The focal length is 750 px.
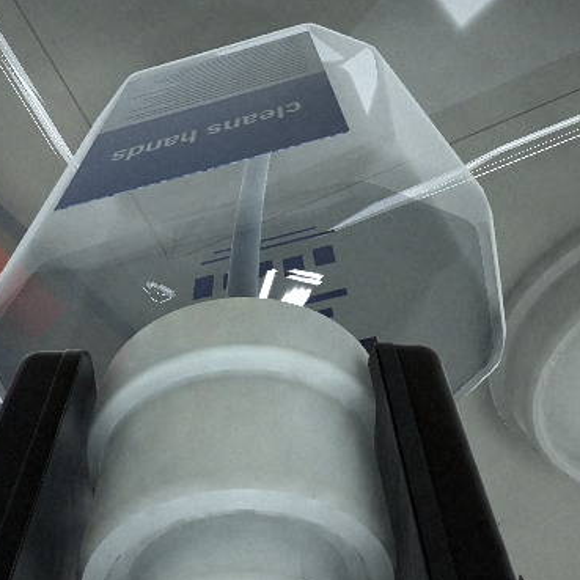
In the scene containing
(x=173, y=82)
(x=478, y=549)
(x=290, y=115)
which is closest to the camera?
(x=478, y=549)

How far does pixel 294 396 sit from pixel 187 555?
1.7cm

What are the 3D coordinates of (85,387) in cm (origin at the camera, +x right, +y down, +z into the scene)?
(-2.0, 0.9, 7.1)

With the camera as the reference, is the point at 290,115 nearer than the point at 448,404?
No

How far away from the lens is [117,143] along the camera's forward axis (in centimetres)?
11.6

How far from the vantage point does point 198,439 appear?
2.33 inches

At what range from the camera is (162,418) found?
0.064 m

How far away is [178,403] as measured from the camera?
65mm

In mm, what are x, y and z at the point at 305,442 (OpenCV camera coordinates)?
(1, 12, 60)

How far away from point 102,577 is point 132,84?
118 millimetres

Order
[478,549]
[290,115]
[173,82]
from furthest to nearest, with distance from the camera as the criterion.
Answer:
[173,82] → [290,115] → [478,549]

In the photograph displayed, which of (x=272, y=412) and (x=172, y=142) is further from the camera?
(x=172, y=142)

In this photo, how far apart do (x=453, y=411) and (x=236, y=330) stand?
0.021m

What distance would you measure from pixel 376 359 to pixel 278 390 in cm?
1.1

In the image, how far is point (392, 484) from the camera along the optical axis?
0.062 m

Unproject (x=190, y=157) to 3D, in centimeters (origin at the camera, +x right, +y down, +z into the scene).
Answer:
(-1.3, -1.8, 10.0)

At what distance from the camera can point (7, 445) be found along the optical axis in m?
0.059

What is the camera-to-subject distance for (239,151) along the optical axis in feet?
0.318

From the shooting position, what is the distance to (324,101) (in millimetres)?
107

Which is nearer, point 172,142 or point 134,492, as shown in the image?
point 134,492

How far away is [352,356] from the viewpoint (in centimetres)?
7.3
